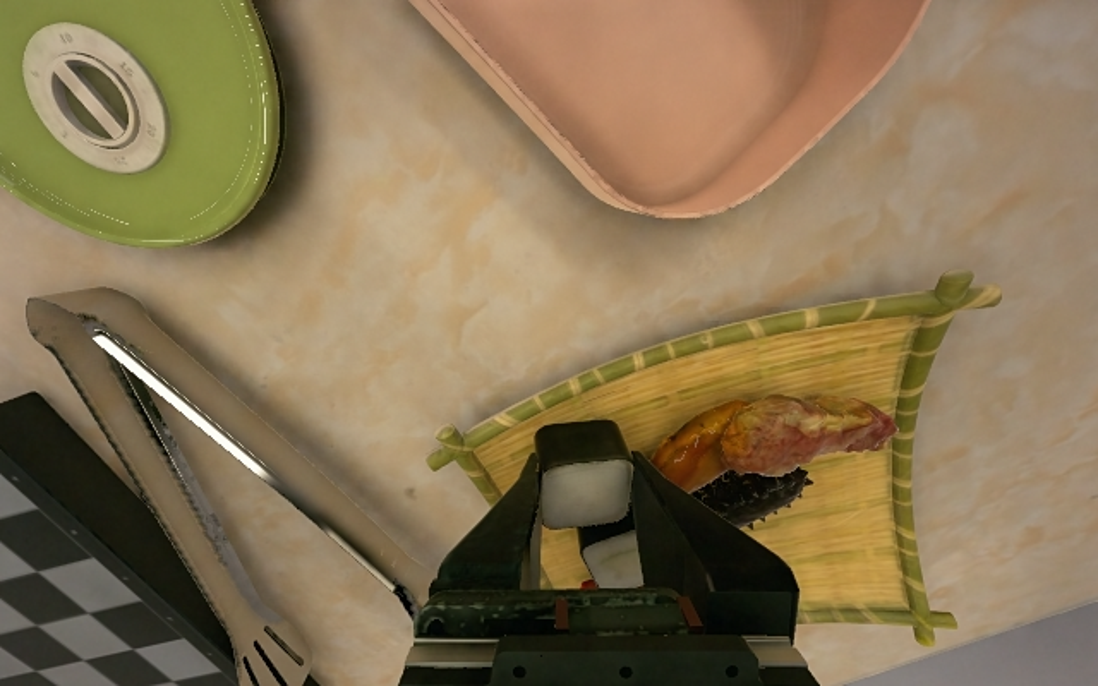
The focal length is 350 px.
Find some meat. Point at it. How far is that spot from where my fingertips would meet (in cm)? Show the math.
Where the fingertips would meet: pixel (582, 483), depth ~ 16.3 cm
Meat: pixel (776, 422), depth ~ 13.6 cm
Ahead = object depth - fingertip depth = 13.6 - 16.3 = -2.7 cm
Right of the fingertips ~ 7.2 cm
Down from the fingertips ~ -3.4 cm
Straight-line distance = sqrt(ahead**2 + right**2 + down**2) = sqrt((-2.7)**2 + 7.2**2 + (-3.4)**2) = 8.4 cm
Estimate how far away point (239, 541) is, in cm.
21.2
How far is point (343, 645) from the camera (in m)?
0.252
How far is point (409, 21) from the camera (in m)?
0.122
